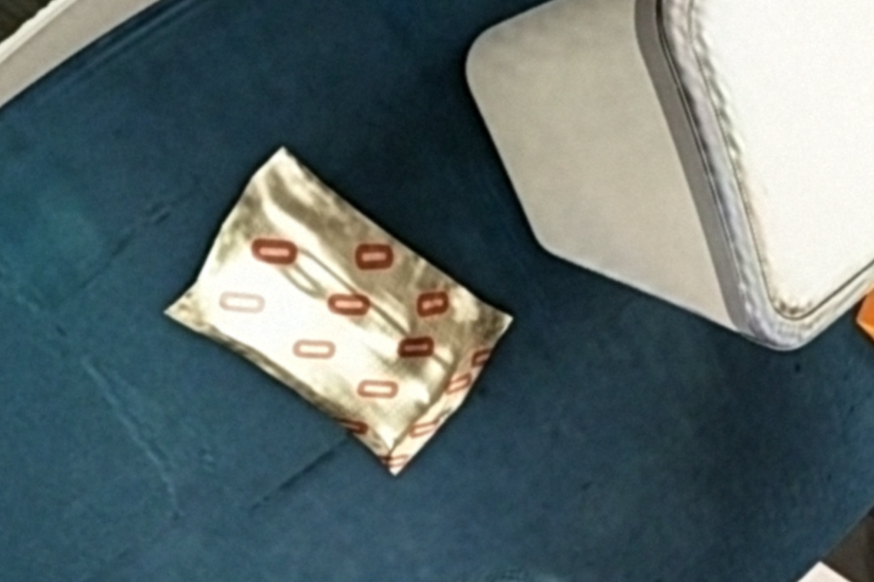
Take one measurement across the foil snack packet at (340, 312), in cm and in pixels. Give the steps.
Actual span: about 8.7 cm
Endpoints: (289, 386), (393, 238)
Apparent span = sqrt((393 - 289)^2 + (386 - 238)^2) = 181 px
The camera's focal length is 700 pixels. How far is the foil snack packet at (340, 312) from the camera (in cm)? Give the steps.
Distance from the camera = focal length * actual span / apparent span = 700 * 8.7 / 181 = 33.6 cm
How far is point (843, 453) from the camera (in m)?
0.516
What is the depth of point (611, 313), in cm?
39.4
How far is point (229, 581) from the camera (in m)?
0.354
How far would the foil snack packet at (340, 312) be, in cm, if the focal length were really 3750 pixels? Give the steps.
Distance from the camera = focal length * actual span / apparent span = 3750 * 8.7 / 181 = 180.2 cm
